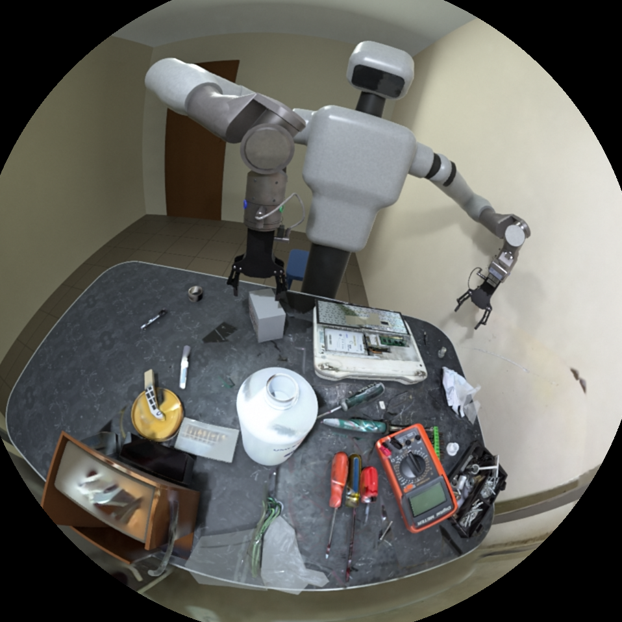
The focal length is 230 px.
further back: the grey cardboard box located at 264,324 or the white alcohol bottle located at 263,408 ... grey cardboard box
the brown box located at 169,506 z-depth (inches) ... 5.6
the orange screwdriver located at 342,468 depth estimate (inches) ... 12.2
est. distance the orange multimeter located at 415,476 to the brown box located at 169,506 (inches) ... 14.1
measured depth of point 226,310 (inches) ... 21.5
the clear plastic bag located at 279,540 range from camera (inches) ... 8.3
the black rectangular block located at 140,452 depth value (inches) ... 9.1
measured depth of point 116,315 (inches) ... 17.3
